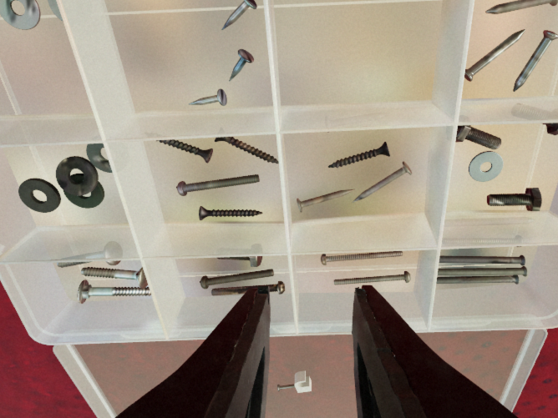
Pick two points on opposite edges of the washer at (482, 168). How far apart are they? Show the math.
True span ≈ 1.4 cm
Opposite edges: (473, 178), (498, 153)
Apparent span = √((498 − 473)² + (178 − 153)²) = 35 px
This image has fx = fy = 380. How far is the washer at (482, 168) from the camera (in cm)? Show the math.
Distance = focal length × true span ÷ apparent span = 380 × 1.4 ÷ 35 = 15.2 cm
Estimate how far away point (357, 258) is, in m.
0.176
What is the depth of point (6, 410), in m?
0.239
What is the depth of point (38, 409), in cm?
23.9
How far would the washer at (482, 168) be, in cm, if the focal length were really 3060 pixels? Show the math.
Distance = focal length × true span ÷ apparent span = 3060 × 1.4 ÷ 35 = 122.4 cm
